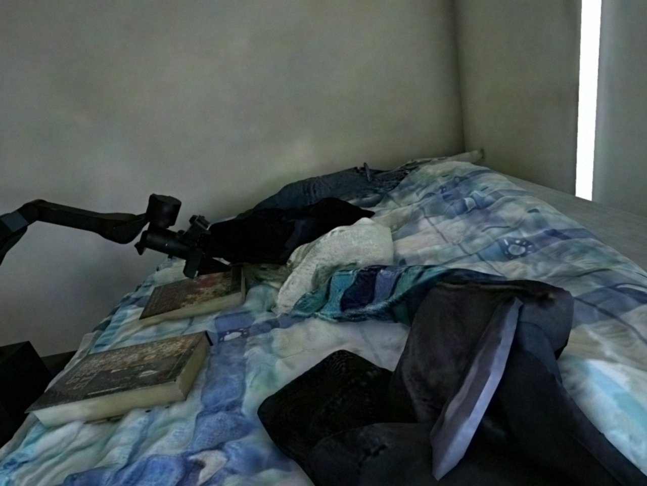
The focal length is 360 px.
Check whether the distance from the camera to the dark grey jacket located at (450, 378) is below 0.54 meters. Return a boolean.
true

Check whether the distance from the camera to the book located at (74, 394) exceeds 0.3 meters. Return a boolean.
true

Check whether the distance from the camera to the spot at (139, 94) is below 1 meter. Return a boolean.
false

